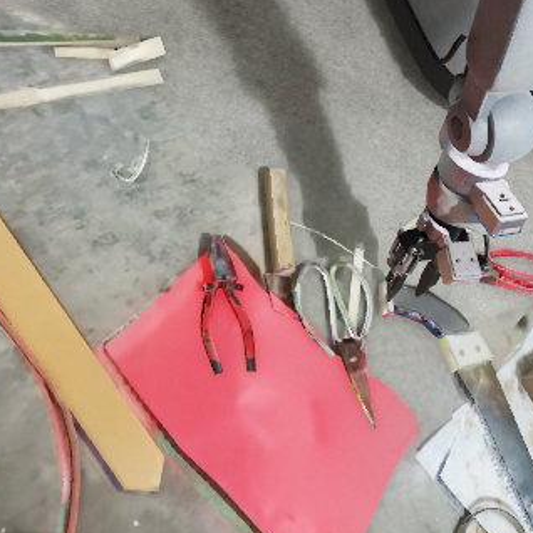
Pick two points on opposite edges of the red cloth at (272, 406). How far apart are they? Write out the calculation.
True size ≈ 37.8 cm
Edges: (162, 293), (374, 511)
Size in the image = √((374 - 162)² + (511 - 293)²) = 304 px
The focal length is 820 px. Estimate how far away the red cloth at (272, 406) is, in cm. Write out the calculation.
Depth = focal length × true size / size in the image = 820 × 37.8 / 304 = 102.0 cm
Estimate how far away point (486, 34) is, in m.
0.790
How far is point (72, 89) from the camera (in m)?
1.096
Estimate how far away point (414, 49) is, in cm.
131.6
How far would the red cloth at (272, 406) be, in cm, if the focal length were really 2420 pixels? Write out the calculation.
Depth = focal length × true size / size in the image = 2420 × 37.8 / 304 = 300.9 cm
